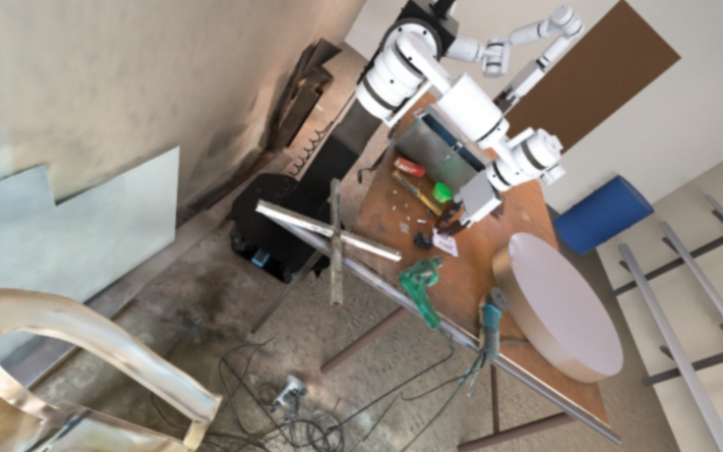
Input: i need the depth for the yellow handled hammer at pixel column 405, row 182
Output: The distance between the lens and the yellow handled hammer at pixel column 405, row 182 is 1.55 m.
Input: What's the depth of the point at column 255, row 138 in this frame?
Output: Seen from the camera, the point at column 255, row 138 lies at a depth of 2.15 m.
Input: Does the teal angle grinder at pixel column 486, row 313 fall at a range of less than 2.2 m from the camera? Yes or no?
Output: yes
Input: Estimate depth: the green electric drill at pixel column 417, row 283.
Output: Along the camera's viewing axis, the green electric drill at pixel column 417, row 283 is 1.12 m out.
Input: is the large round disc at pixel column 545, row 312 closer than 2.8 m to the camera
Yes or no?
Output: yes
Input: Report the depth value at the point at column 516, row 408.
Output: The range from the camera to the point at column 516, row 408 is 2.16 m.
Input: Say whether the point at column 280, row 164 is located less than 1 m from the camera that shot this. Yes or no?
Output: no
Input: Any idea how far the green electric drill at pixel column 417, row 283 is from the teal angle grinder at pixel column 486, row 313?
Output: The real-world distance between the green electric drill at pixel column 417, row 283 and the teal angle grinder at pixel column 486, row 313 is approximately 0.31 m.
